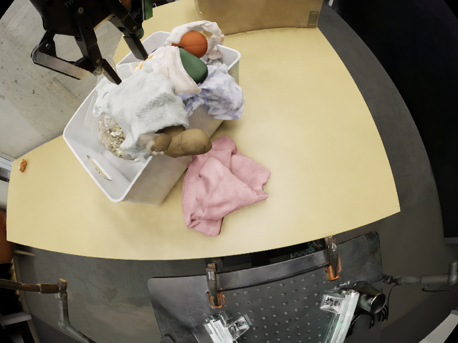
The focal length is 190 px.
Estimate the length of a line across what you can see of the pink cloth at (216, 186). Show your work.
Real size ≈ 18.5 cm
Edges: (183, 212), (252, 160)
Size in pixels = √((252 − 183)² + (212 − 160)²) = 86 px
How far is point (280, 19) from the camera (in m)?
0.528
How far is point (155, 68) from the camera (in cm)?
29.4
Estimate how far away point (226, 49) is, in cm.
35.1
